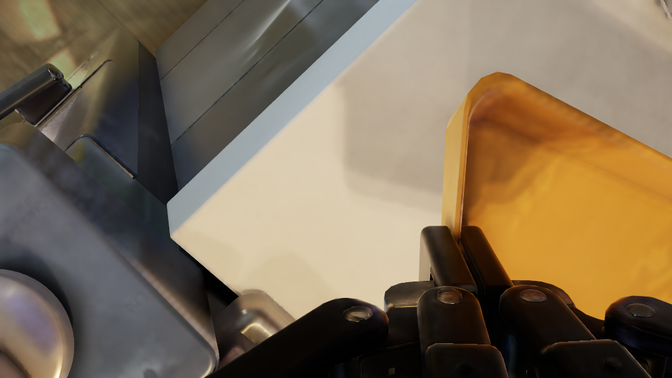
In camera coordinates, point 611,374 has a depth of 3.8 inches.
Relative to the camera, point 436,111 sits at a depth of 10.3 inches.
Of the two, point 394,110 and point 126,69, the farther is point 126,69.
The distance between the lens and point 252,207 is 9.9 inches.
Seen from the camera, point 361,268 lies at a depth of 10.7 inches.
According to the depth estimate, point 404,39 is 9.8 inches from the camera.
